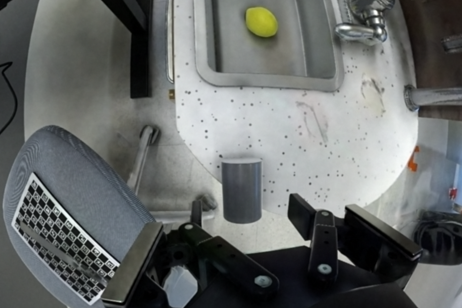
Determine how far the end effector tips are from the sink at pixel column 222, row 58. 217 mm
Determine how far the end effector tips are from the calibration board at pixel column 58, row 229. 421 mm
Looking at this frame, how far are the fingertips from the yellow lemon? 237 mm
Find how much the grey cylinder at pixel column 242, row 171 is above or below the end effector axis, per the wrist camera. 16 mm up
